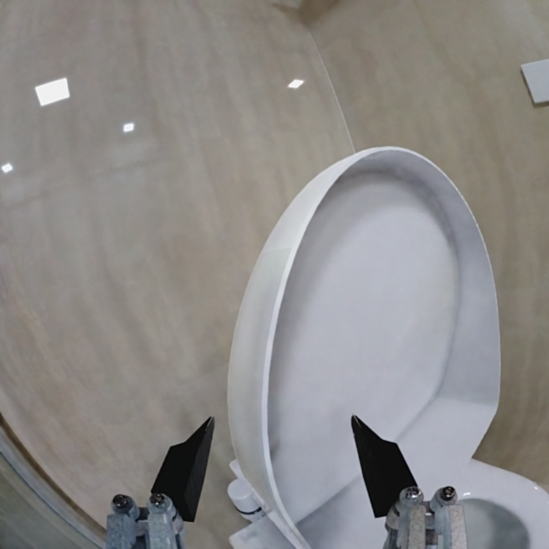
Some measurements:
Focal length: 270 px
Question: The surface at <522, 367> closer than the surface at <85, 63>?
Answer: no

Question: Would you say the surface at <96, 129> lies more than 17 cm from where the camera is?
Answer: yes

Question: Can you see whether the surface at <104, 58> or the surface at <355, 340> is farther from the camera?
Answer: surface at <104, 58>

